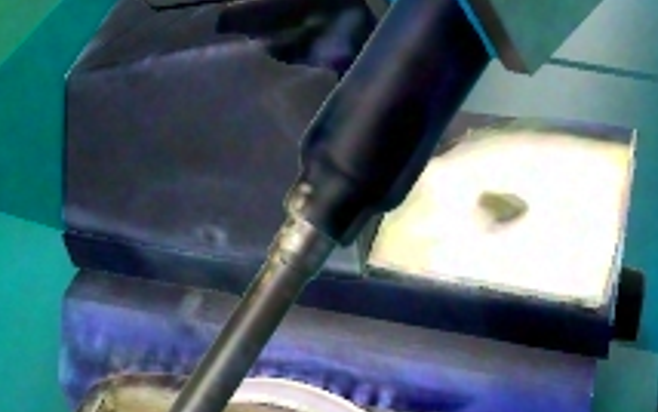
Estimate how far from the lens the soldering iron at column 370, row 136 is.
=> Estimated at 0.160 m.
Estimate how far from the lens pixel column 72, row 213 is.
=> Estimated at 0.278 m.
Estimate how far from the lens the white ring at column 345, row 410 is.
=> Estimated at 0.246 m.
Estimate how far from the lens the white sponge at column 564, row 213 is.
=> Estimated at 0.267 m.
Estimate how far from the lens pixel column 305, row 235 is.
=> Estimated at 0.164 m.
Estimate how far from the lens pixel column 201, row 213 is.
=> Estimated at 0.267 m.
From pixel column 72, row 213, how far is the soldering iron at column 370, row 136?
=> About 0.141 m, straight-line.
Report the point-to-point distance between the white ring at column 345, row 410 and the white sponge at column 564, row 213.
=> 0.076 m or so.
